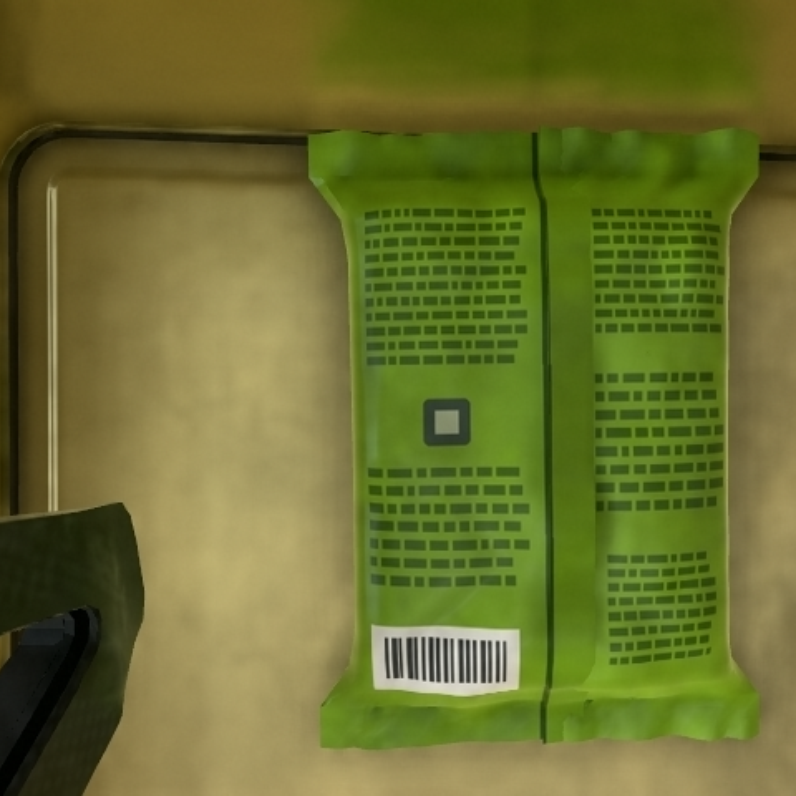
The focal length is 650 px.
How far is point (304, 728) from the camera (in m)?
0.140
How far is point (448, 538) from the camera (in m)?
0.114
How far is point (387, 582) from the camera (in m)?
0.115
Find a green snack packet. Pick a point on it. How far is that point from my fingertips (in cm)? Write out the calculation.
Where the fingertips would meet: at (561, 562), depth ≈ 7.1 cm
Green snack packet: at (493, 397), depth ≈ 11.3 cm
Ahead = object depth − fingertip depth = 11.3 − 7.1 = 4.2 cm
Right of the fingertips ≈ -0.7 cm
Down from the fingertips ≈ -1.8 cm
Distance = √(ahead² + right² + down²) = √(4.2² + (-0.7)² + (-1.8)²) = 4.6 cm
